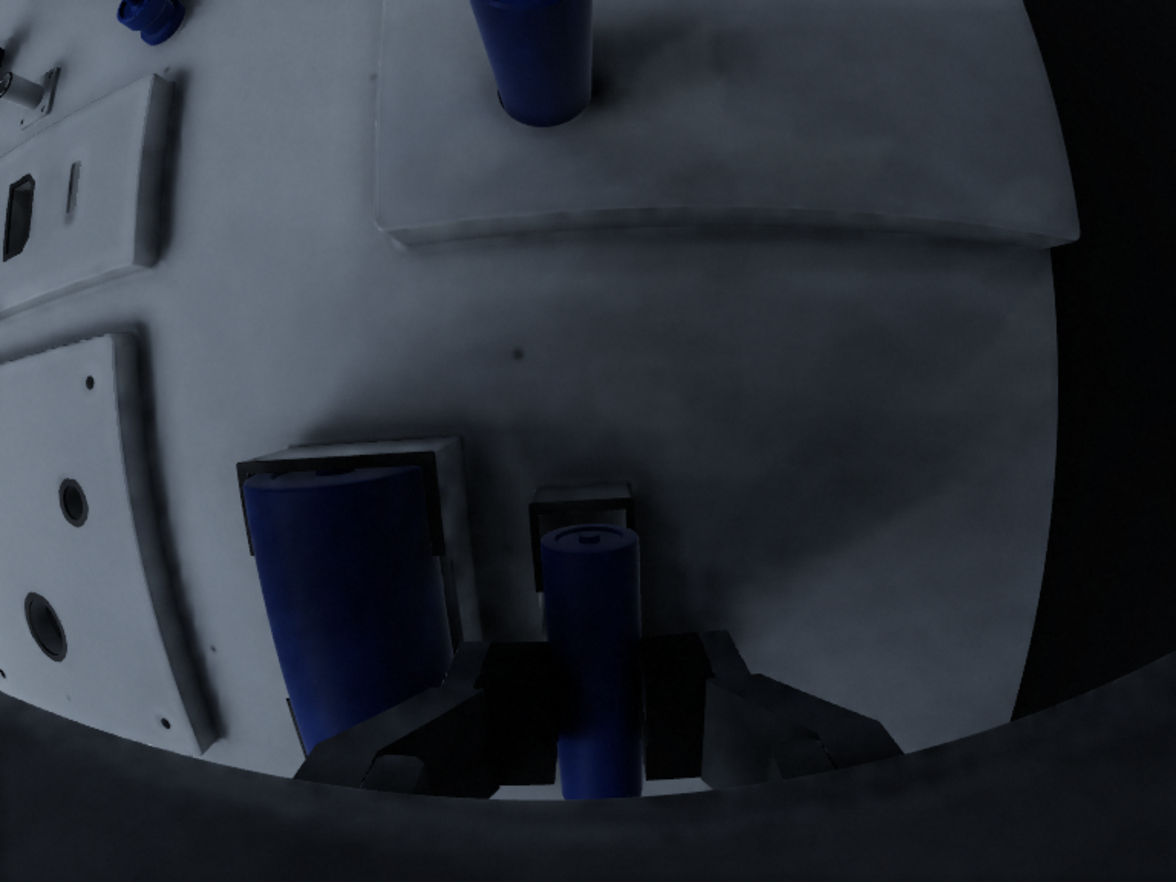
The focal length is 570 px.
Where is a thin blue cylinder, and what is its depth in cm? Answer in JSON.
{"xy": [576, 613], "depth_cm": 7.8}
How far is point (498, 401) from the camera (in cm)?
10.8
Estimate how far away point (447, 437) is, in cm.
10.9
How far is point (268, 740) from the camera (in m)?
0.119
